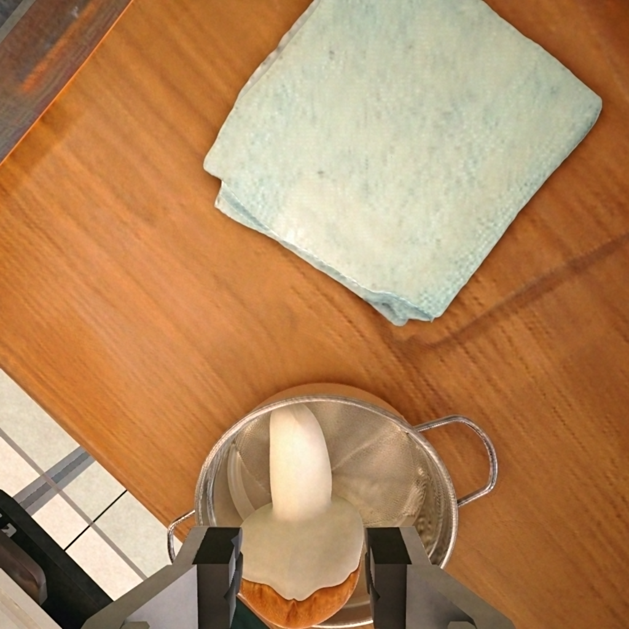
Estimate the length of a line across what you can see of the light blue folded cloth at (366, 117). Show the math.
True span ~ 10.8 cm
Opposite edges: (278, 46), (506, 229)
Apparent span = sqrt((506 - 278)**2 + (229 - 46)**2) = 292 px
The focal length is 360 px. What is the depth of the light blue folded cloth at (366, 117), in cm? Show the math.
Distance = focal length * true span / apparent span = 360 * 10.8 / 292 = 13.3 cm
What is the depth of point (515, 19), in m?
0.132
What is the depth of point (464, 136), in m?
0.133
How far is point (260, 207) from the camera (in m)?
0.141
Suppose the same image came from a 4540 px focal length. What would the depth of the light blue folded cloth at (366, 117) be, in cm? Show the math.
Distance = focal length * true span / apparent span = 4540 * 10.8 / 292 = 167.9 cm
